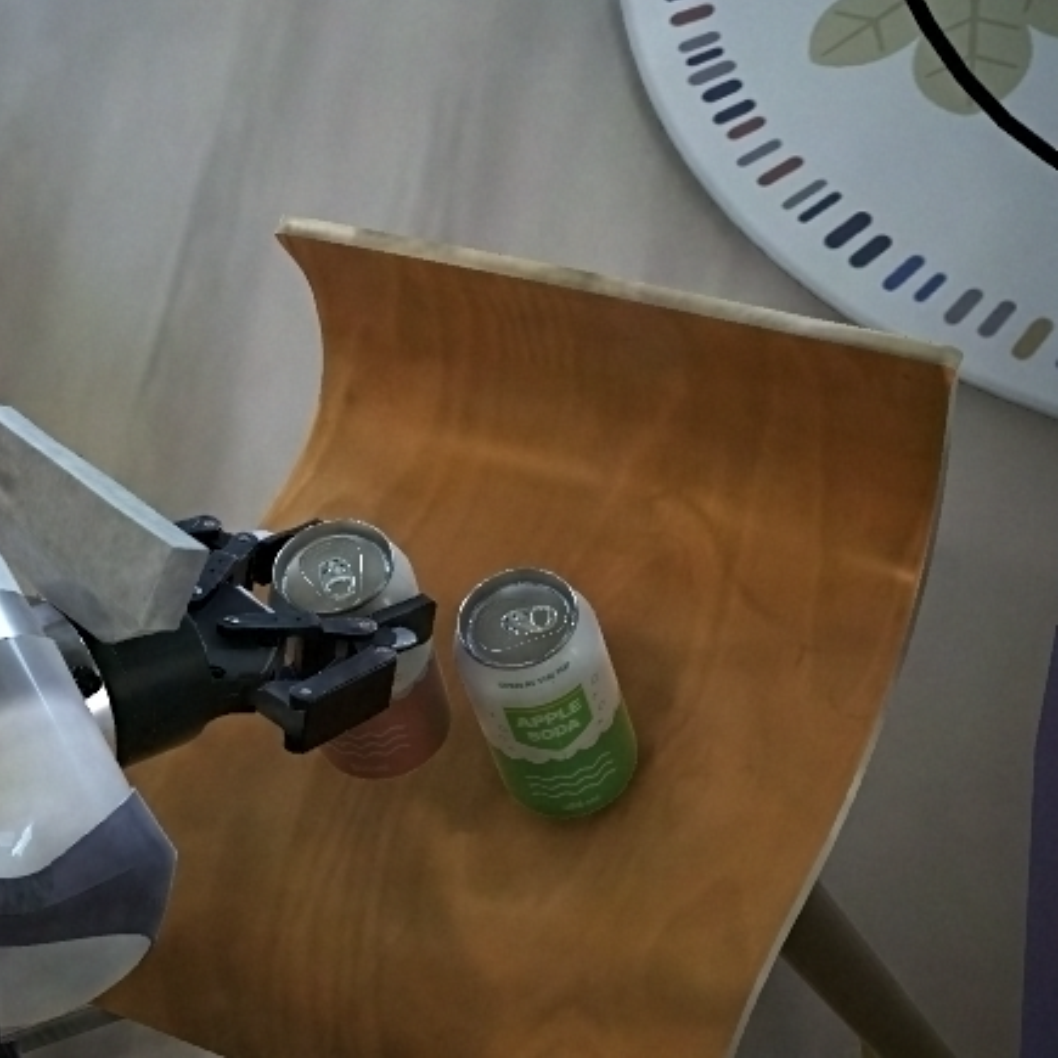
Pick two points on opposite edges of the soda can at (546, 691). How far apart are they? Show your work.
Real size ≈ 6.4 cm
Endpoints: (476, 715), (612, 670)
Size in pixels = sqrt((612 - 476)^2 + (715 - 670)^2) = 143 px
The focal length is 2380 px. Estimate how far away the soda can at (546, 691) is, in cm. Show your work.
Distance = focal length * real size / size in pixels = 2380 * 6.4 / 143 = 106.5 cm
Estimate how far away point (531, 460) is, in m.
1.225
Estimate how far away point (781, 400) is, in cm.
113.2
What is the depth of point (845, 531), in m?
1.140
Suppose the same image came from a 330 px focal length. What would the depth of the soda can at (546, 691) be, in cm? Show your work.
Distance = focal length * real size / size in pixels = 330 * 6.4 / 143 = 14.8 cm
